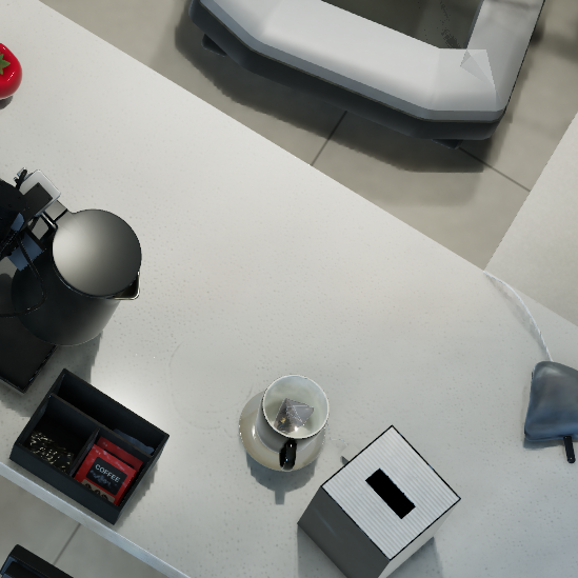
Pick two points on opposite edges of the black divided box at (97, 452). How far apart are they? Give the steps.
True size ≈ 16.5 cm
Edges: (34, 411), (143, 481)
Apparent size = √((143 − 34)² + (481 − 411)²) = 130 px
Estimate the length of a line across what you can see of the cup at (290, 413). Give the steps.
True size ≈ 10.8 cm
Edges: (266, 446), (315, 382)
Apparent size = √((315 − 266)² + (446 − 382)²) = 81 px
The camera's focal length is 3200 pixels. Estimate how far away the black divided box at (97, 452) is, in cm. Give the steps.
Depth = focal length × true size / apparent size = 3200 × 16.5 / 130 = 406.2 cm
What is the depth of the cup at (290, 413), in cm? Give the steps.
Depth = focal length × true size / apparent size = 3200 × 10.8 / 81 = 426.7 cm
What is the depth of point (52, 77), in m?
4.319
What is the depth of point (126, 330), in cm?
421.9
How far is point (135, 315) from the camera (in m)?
4.229
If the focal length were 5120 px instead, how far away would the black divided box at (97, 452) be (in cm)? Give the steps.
Depth = focal length × true size / apparent size = 5120 × 16.5 / 130 = 649.8 cm
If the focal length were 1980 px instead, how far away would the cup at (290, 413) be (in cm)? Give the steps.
Depth = focal length × true size / apparent size = 1980 × 10.8 / 81 = 264.0 cm
